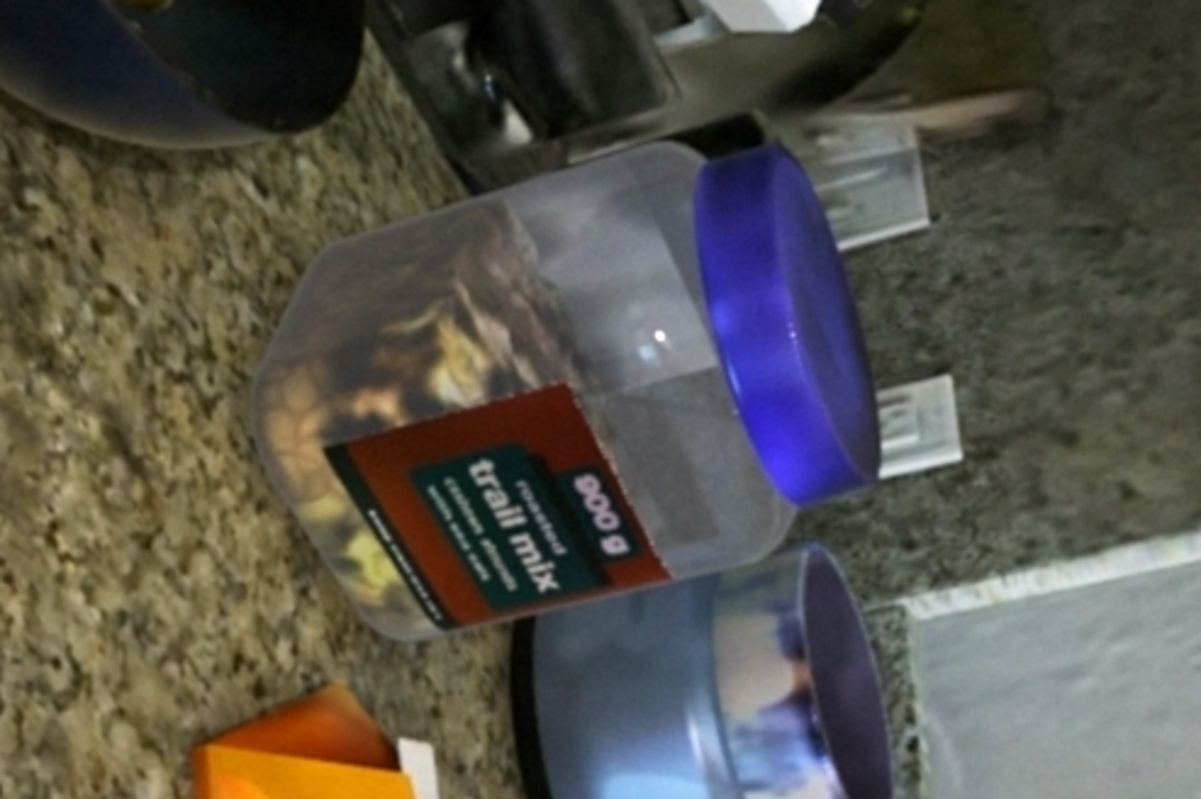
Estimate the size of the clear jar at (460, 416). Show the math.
Physical span ≈ 14.5 cm
Opposite edges: (265, 468), (717, 348)
Apparent span = √((717 − 265)² + (468 − 348)²) = 468 px
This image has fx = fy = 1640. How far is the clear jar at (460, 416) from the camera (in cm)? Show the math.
Depth = focal length × physical span / apparent span = 1640 × 14.5 / 468 = 50.8 cm
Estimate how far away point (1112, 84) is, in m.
1.135
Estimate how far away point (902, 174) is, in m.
1.148
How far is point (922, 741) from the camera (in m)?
0.829
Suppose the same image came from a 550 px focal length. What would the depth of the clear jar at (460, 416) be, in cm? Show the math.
Depth = focal length × physical span / apparent span = 550 × 14.5 / 468 = 17.0 cm
